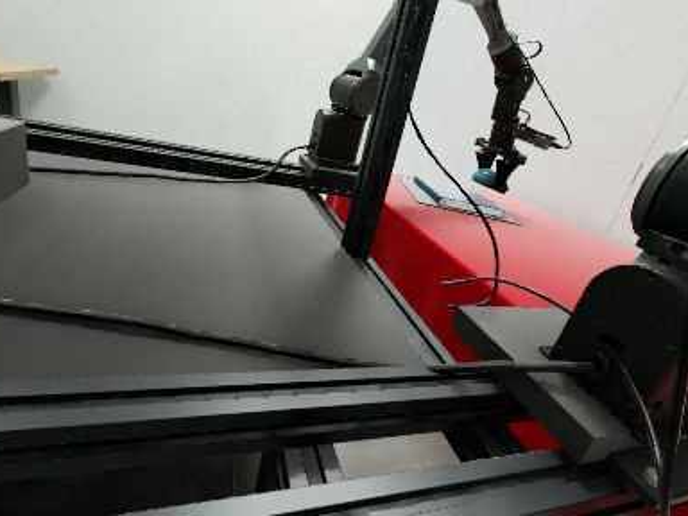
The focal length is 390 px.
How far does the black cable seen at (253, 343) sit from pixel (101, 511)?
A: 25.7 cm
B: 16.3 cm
A
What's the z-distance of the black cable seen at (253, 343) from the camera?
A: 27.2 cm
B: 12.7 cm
A
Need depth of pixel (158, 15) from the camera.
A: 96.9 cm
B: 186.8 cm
B
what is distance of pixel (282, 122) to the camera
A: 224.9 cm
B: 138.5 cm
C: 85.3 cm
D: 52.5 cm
A
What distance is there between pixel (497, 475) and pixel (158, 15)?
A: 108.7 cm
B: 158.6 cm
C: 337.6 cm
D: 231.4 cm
D
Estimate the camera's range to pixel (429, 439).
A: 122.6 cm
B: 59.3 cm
A
